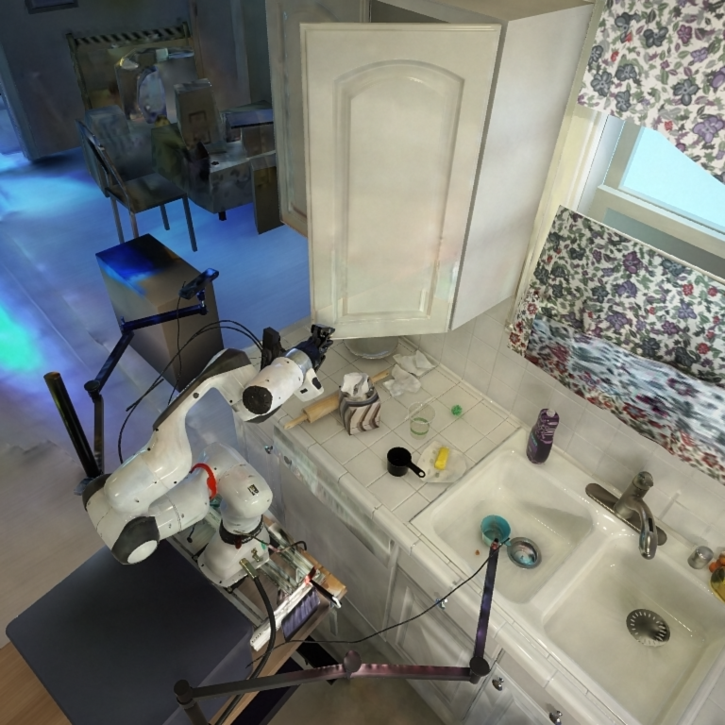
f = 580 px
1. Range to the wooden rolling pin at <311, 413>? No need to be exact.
1.9 metres
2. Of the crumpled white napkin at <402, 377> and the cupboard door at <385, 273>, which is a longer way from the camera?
the crumpled white napkin
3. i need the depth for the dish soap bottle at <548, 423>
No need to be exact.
1.7 metres
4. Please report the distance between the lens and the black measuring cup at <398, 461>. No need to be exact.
1.9 metres
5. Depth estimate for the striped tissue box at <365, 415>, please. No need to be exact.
1.9 metres
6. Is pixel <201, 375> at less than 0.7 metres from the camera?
no
